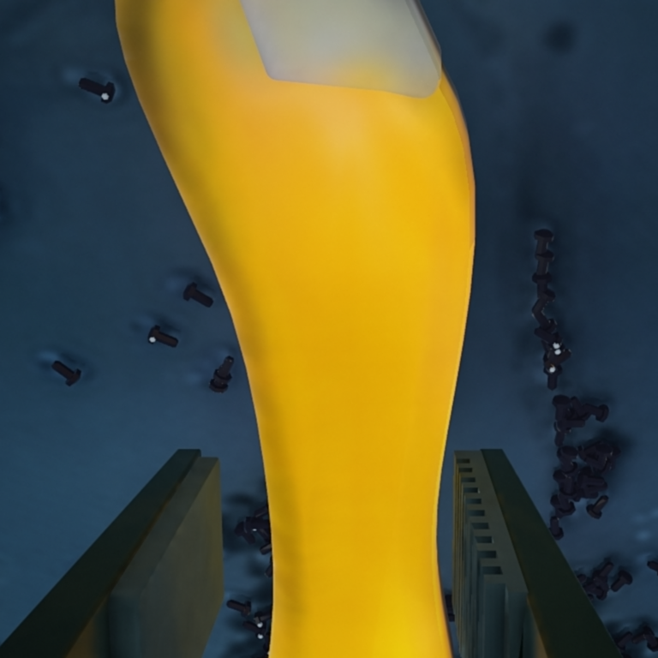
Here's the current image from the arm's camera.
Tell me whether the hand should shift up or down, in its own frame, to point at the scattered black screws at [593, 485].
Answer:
down
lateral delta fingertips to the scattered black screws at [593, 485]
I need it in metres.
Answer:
right by 0.053
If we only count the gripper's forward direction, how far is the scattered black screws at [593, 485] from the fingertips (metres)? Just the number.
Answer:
0.066
